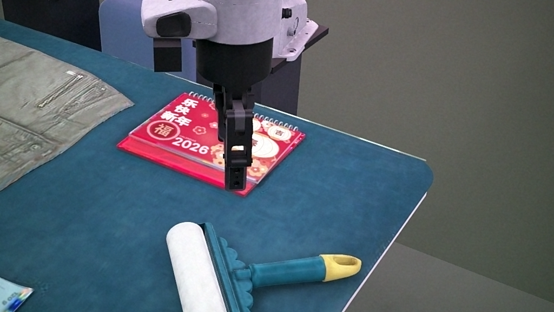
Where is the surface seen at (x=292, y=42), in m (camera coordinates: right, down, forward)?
(0.029, -0.205, 1.354)

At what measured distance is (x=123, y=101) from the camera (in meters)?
1.171

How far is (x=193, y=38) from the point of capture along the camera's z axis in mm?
681

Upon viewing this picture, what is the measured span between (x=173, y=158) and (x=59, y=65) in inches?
13.28

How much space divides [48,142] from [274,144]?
0.321 metres

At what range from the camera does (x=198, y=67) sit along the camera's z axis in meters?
0.726

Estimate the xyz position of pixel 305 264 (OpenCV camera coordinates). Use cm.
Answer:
(3.3, 12.3, 85.3)

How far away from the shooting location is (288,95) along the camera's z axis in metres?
1.404

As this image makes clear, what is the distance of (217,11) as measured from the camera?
0.665m

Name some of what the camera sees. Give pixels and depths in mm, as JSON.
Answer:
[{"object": "lint roller", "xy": [200, 246], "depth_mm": 850}]

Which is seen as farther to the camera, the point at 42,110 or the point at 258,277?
the point at 42,110

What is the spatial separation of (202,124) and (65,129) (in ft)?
0.654

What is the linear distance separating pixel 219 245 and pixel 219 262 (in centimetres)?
4.6

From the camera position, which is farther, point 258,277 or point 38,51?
point 38,51

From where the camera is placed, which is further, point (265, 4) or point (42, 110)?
point (42, 110)

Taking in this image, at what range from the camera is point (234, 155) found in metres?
0.722

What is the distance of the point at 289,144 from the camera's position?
108.8 centimetres

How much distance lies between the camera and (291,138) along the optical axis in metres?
1.102
